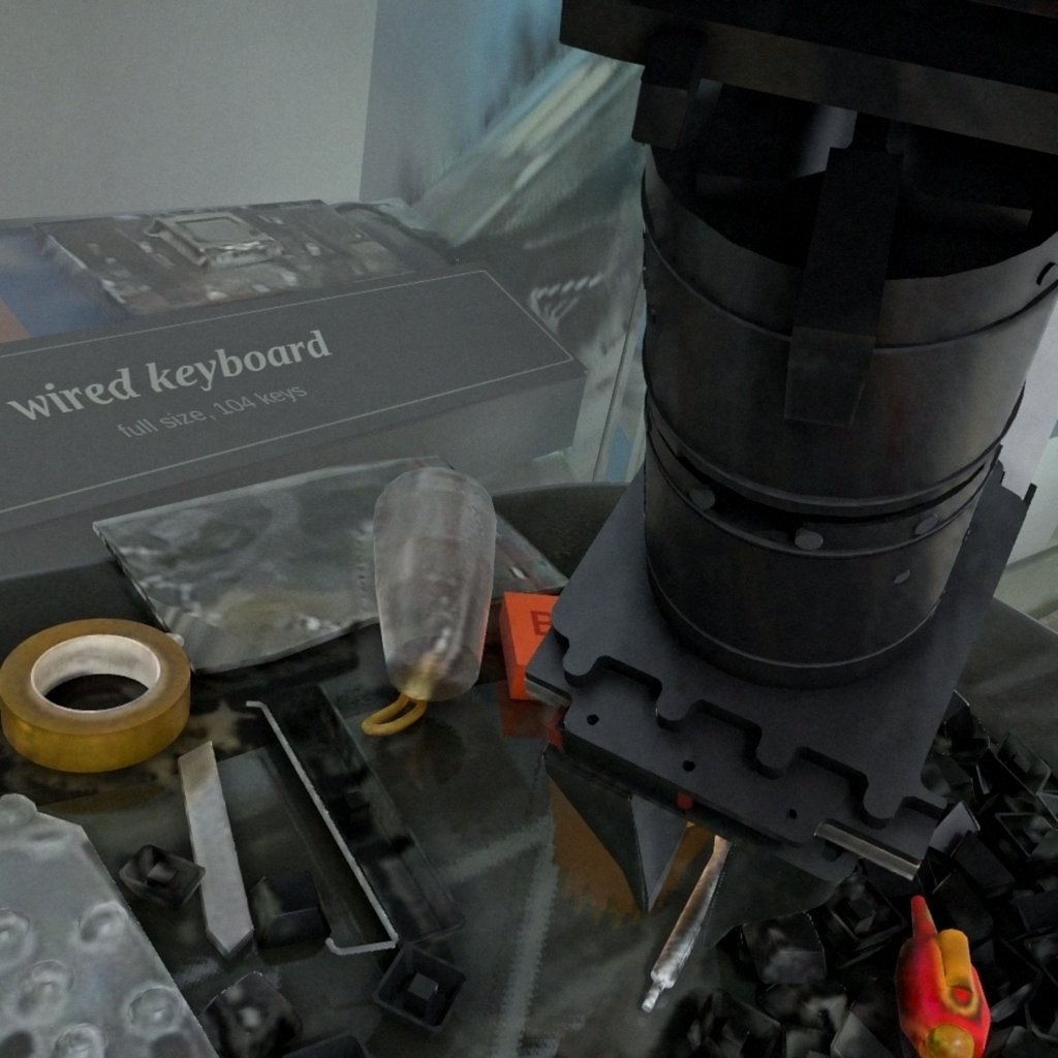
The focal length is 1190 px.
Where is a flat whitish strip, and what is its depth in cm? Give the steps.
Pixel: (219, 880)
Edges: (193, 856), (234, 848)
Apparent size = √((234 − 193)² + (856 − 848)²) = 42 px
True size ≈ 1.0 cm
Depth = focal length × true size / apparent size = 1190 × 1.0 / 42 = 28.3 cm
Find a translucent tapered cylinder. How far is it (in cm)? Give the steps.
Pixel: (439, 540)
Edges: (375, 584), (492, 584)
Apparent size = 492 − 375 = 117 px
True size ≈ 3.8 cm
Depth = focal length × true size / apparent size = 1190 × 3.8 / 117 = 38.6 cm
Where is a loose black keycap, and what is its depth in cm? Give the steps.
Pixel: (241, 1010)
Edges: (225, 990), (273, 1052)
Apparent size = √((273 − 225)² + (1052 − 990)²) = 78 px
True size ≈ 1.7 cm
Depth = focal length × true size / apparent size = 1190 × 1.7 / 78 = 25.9 cm
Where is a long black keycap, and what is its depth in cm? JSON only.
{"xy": [336, 774], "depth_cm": 33.6}
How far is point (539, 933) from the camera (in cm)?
30.4
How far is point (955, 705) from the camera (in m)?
0.373
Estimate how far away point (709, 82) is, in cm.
15.7
